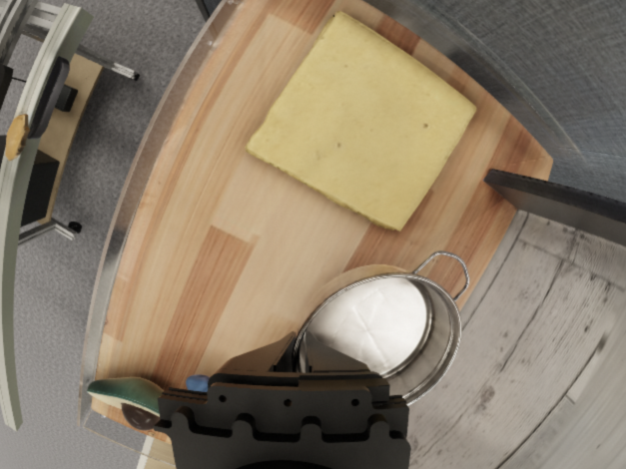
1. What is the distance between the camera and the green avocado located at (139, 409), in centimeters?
17.6
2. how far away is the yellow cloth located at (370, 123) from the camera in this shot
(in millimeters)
180
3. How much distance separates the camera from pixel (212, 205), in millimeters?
185
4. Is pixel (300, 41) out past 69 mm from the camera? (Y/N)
Y.
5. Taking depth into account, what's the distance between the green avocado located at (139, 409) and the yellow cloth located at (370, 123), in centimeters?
24.9
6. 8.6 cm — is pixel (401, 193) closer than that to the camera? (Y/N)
N.
